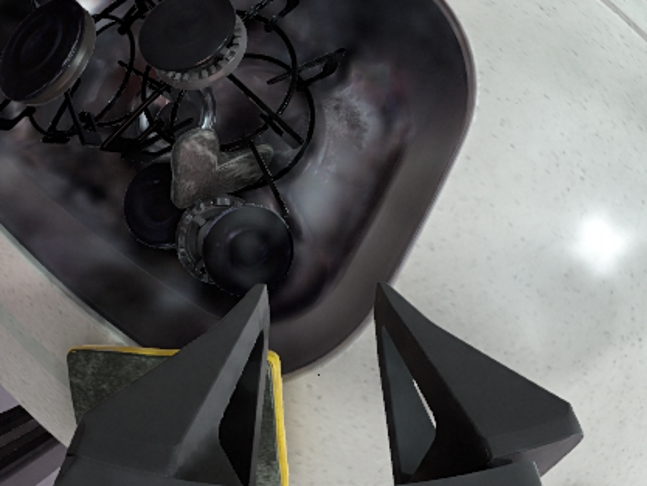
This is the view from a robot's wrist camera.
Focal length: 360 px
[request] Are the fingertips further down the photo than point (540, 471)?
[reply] no
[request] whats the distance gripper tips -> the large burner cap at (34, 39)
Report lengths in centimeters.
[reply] 31.4
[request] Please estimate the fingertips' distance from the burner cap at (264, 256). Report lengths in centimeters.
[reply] 17.8
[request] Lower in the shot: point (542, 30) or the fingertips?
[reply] the fingertips
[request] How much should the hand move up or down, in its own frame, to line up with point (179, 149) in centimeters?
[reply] up: 0.5
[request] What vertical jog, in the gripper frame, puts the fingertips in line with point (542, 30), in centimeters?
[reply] up: 9.9
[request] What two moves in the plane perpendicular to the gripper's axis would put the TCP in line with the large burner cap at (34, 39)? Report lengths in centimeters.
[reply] left: 23.9, up: 10.5
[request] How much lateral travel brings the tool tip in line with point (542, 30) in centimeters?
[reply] right: 15.3
